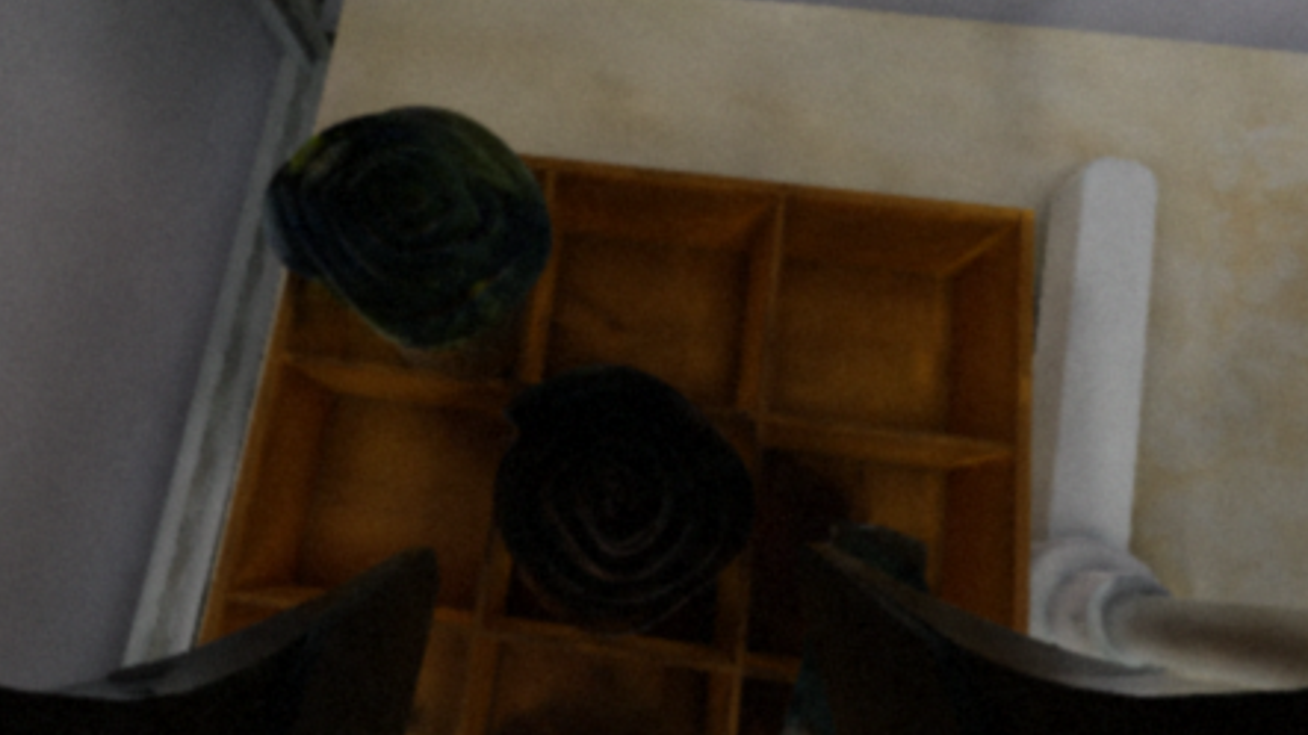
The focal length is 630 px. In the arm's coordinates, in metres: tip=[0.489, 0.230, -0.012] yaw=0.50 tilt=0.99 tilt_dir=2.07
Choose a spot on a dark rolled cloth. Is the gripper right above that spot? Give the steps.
Dark rolled cloth: pixel (568, 485)
Where the gripper would land: (613, 540)
Gap right in the picture: about -0.013 m
Gap up in the picture: about 0.016 m
Picture right, in the arm's axes = (cos(yaw), sin(yaw)) = (cos(0.50), sin(0.50)) = (0.878, 0.479)
Picture up, in the arm's axes = (-sin(yaw), cos(yaw)) = (-0.479, 0.878)
Move = gap right * picture right + gap up * picture up = -0.013 * (0.878, 0.479) + 0.016 * (-0.479, 0.878) = (-0.019, 0.008) m
Goal = tip + move = (0.489, 0.230) + (-0.019, 0.008) = (0.470, 0.238) m
Length of the move = sqrt((-0.019)^2 + 0.008^2) = 0.021 m
Lined up (within 0.02 m)? 0.021 >= 0.02, so no
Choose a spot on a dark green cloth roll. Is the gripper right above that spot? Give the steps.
Dark green cloth roll: pixel (361, 196)
Where the gripper would land: (613, 540)
Gap right in the picture: about -0.079 m
Gap up in the picture: about 0.109 m
Picture right, in the arm's axes = (cos(yaw), sin(yaw)) = (cos(0.50), sin(0.50)) = (0.878, 0.479)
Picture up, in the arm's axes = (-sin(yaw), cos(yaw)) = (-0.479, 0.878)
Move = gap right * picture right + gap up * picture up = -0.079 * (0.878, 0.479) + 0.109 * (-0.479, 0.878) = (-0.122, 0.058) m
Goal = tip + move = (0.489, 0.230) + (-0.122, 0.058) = (0.367, 0.288) m
Length of the move = sqrt((-0.122)^2 + 0.058^2) = 0.135 m
Lined up (within 0.02 m)? 0.135 >= 0.02, so no
